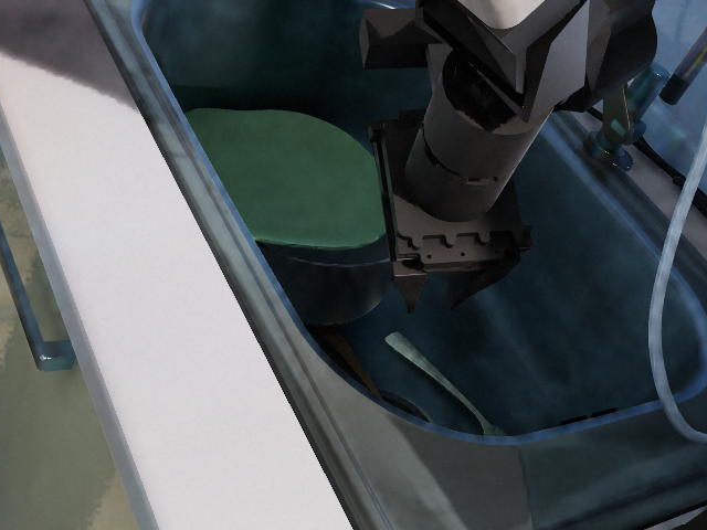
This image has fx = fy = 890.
1. Of the tap lever at (620, 114) and the hose at (703, 155), which has the smaller depth?
The closer one is the hose.
2. Looking at this photo, what's the depth of the spoon at (335, 338)?
About 748 mm from the camera.
3. is the point at (391, 81) more distant from the lens than the point at (623, 34)
True or false?
True.
4. From the camera, how far is the point at (445, 309)?
The camera is 838 mm from the point at (445, 309).
5. Which is farther away in this picture, the point at (191, 25) or the point at (433, 519)?
The point at (191, 25) is the farther one.
6. I want to know how far the point at (204, 488) is from the camera.
It's about 398 mm away.
7. I'd like to know the distance between the point at (664, 93) and the spoon at (335, 338).
Roughly 344 mm in a straight line.
